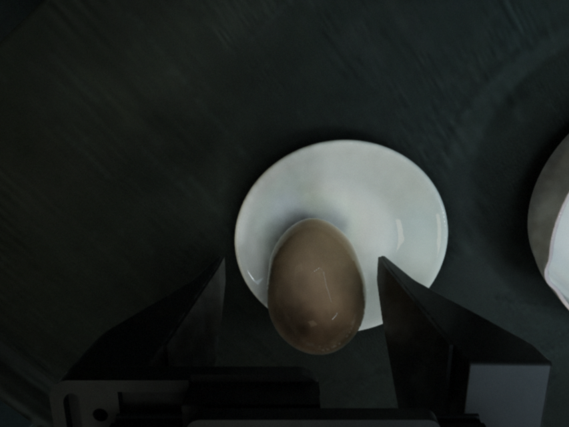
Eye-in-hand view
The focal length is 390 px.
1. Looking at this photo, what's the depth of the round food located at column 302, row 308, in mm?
Roughly 154 mm
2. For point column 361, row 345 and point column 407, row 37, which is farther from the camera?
Point column 361, row 345
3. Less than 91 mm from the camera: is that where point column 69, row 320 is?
Nope
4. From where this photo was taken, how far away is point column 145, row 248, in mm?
Roughly 197 mm
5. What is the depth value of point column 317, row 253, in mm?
Roughly 153 mm
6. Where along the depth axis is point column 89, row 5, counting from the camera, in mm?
Roughly 157 mm
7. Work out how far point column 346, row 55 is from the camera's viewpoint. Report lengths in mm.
Roughly 162 mm
